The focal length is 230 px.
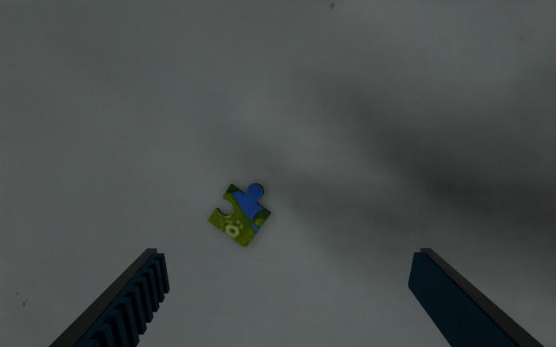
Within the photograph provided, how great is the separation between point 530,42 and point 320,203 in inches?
6.36

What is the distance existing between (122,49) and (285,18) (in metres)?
0.14

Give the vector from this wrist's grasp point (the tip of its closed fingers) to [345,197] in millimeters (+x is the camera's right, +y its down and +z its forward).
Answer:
(48, -18, 91)

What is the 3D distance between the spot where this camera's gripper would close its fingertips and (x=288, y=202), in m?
0.10

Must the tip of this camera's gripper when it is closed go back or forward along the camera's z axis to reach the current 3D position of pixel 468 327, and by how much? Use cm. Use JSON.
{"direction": "back", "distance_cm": 2.7}

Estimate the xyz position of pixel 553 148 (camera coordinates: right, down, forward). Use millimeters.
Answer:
(172, -15, 144)

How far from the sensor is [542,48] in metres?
0.14

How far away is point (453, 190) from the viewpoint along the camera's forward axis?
0.16 m

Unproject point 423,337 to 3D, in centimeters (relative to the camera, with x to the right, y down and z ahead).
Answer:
(11.5, 13.0, 18.3)

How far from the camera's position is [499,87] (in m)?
0.14

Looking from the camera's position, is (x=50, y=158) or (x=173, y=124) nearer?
(x=173, y=124)

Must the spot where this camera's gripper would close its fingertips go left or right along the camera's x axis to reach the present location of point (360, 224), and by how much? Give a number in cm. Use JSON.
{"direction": "right", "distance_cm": 5.9}

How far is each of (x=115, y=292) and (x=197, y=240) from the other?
0.511 feet

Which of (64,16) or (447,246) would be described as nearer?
(447,246)

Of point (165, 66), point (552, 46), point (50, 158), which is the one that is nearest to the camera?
point (552, 46)

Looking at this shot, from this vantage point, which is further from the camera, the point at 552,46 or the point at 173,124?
the point at 173,124

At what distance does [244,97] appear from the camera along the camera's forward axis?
182 millimetres

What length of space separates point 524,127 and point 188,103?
0.775ft

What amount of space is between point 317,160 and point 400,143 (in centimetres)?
5.9

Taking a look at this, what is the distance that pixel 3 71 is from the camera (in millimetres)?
233

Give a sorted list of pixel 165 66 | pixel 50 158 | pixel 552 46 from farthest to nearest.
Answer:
pixel 50 158, pixel 165 66, pixel 552 46

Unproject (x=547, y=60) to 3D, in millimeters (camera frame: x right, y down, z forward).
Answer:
(160, -67, 138)

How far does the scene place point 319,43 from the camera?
164 mm

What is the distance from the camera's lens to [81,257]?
0.25m

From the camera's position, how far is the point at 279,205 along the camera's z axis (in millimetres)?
191

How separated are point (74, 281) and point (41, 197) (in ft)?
0.33

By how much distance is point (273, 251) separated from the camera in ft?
0.66
